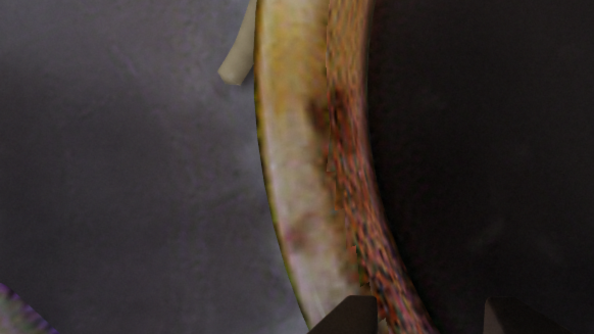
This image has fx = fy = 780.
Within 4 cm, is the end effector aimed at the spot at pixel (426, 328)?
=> Yes.
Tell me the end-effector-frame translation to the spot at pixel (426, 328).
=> Right: 0.2 cm, down: 1.9 cm and forward: 3.5 cm.
